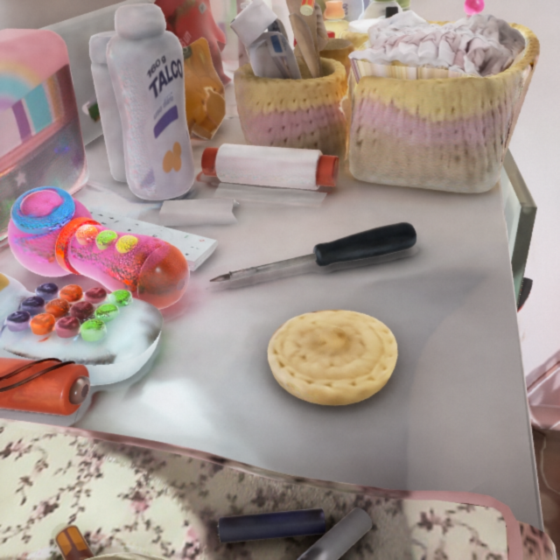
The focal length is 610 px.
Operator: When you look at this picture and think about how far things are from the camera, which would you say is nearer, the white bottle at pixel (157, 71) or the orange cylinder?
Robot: orange cylinder
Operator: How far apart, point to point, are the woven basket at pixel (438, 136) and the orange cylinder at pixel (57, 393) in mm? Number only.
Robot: 385
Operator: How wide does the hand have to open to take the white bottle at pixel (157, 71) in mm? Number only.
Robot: 57
